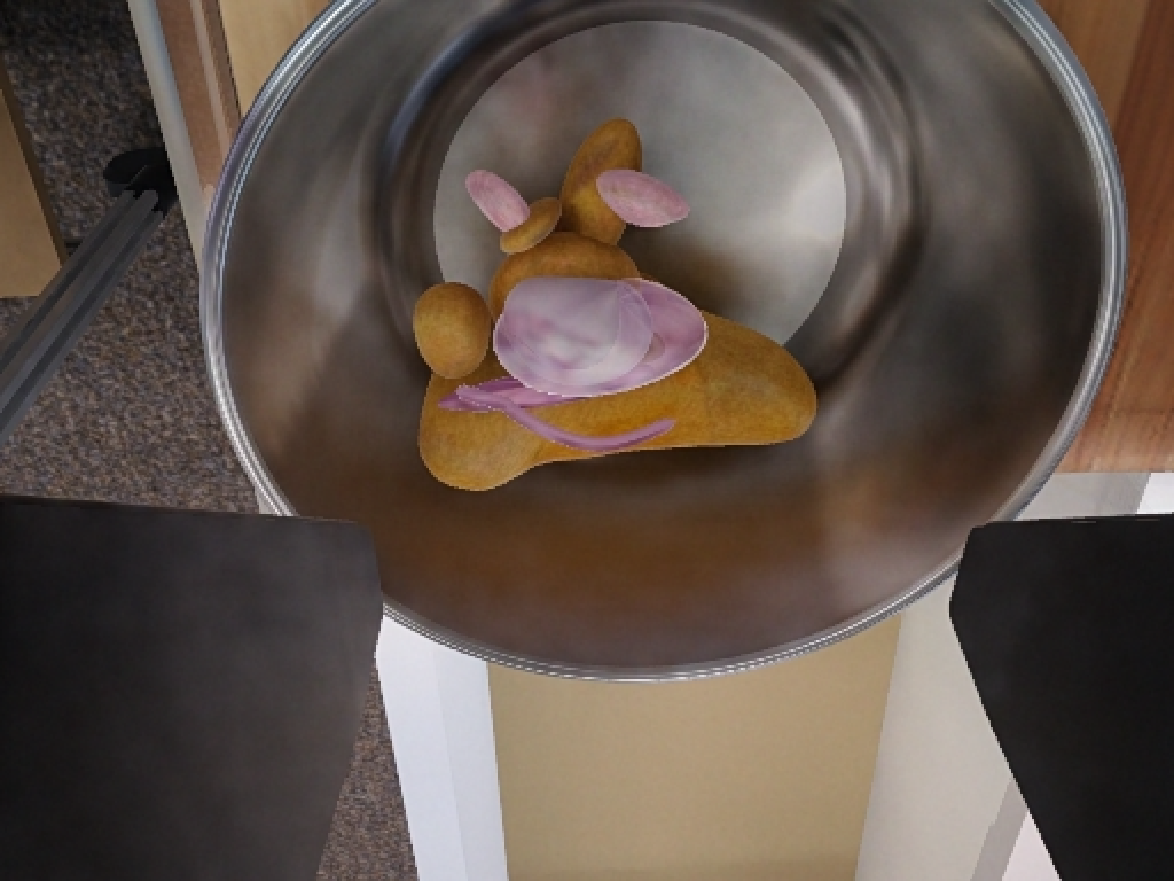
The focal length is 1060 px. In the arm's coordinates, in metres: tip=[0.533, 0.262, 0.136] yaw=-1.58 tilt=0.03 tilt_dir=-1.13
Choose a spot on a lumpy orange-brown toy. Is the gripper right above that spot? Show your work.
Lumpy orange-brown toy: pixel (585, 361)
Going straight down, the gripper lands at: (636, 331)
Error right in the picture: about -0.007 m
Error up in the picture: about -0.002 m
Picture right, in the arm's axes = (cos(yaw), sin(yaw)) = (cos(-1.58), sin(-1.58)) = (-0.009, -1.000)
Picture up, in the arm's axes = (-sin(yaw), cos(yaw)) = (1.000, -0.009)
Move = error right * picture right + error up * picture up = -0.007 * (-0.009, -1.000) + (-0.002) * (1.000, -0.009) = (-0.002, 0.007) m
Target = tip + move = (0.533, 0.262) + (-0.002, 0.007) = (0.531, 0.269) m
Distance to move = sqrt((-0.002)^2 + 0.007^2) = 0.007 m
Lined up (within 0.02 m)? 0.007 < 0.02, so yes
